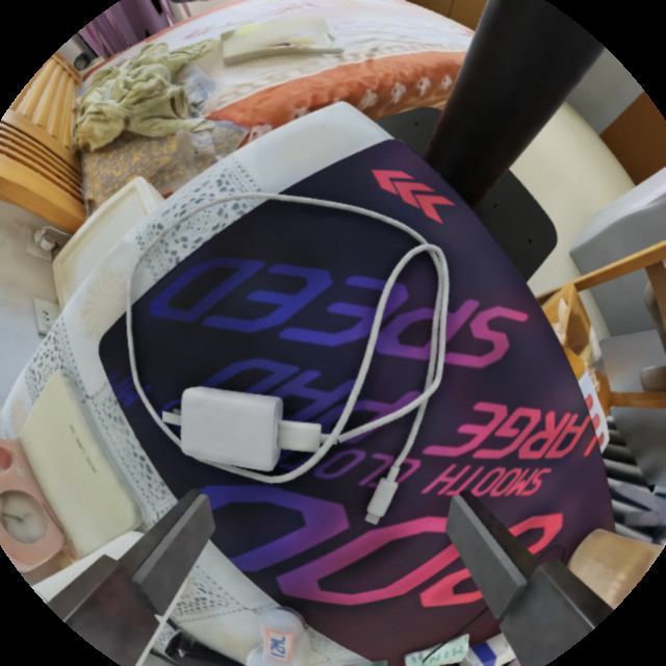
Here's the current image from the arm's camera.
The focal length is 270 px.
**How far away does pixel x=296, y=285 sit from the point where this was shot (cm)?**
16.4

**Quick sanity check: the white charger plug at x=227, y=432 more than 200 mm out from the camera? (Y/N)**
N

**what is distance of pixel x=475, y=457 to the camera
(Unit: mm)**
151

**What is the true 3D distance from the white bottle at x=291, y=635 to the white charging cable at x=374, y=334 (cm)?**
22.2

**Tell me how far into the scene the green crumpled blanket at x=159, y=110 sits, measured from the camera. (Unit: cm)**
39.8

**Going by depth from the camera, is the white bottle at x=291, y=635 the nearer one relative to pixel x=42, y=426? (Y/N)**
Y

